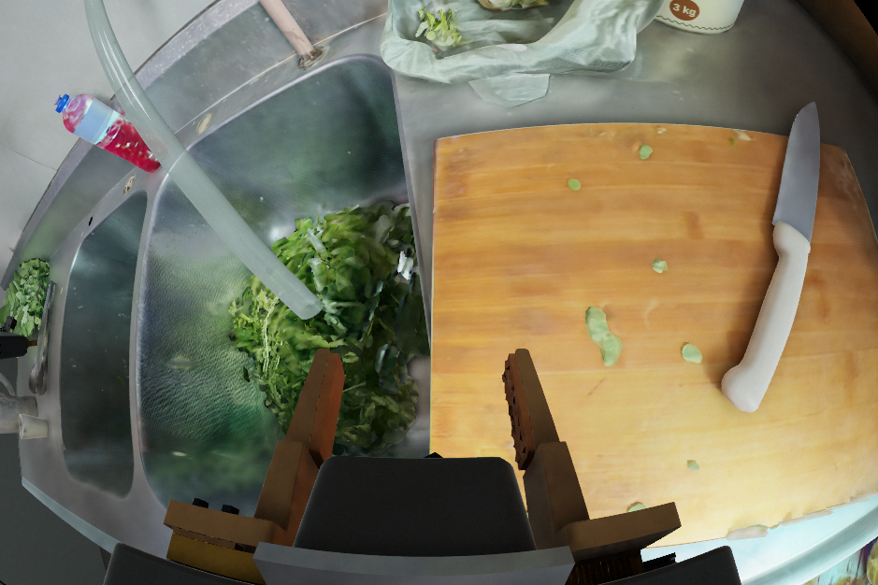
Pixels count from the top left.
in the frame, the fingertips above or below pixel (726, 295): Below.
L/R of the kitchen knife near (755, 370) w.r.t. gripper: Right.
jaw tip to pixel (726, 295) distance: 0.205 m.
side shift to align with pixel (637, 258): 0.134 m to the right.
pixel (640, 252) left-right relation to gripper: Right.
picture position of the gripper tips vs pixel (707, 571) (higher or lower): Higher.
